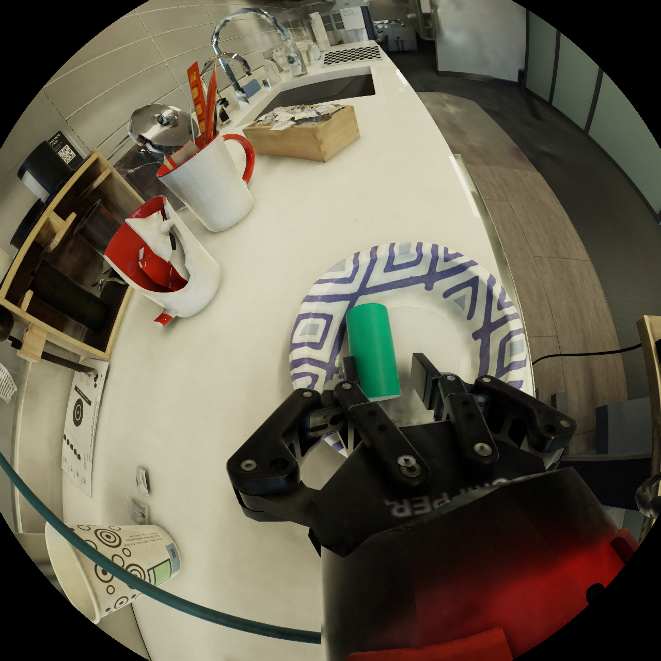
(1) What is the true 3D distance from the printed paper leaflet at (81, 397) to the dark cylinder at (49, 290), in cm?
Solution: approx. 17 cm
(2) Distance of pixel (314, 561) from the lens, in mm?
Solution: approx. 137 mm
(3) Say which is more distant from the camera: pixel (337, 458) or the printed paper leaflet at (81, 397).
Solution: the printed paper leaflet at (81, 397)
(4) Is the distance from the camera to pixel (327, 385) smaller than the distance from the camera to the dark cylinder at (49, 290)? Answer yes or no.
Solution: yes
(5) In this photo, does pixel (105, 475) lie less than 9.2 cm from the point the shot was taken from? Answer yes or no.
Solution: no
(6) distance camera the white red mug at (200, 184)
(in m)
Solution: approx. 0.23 m
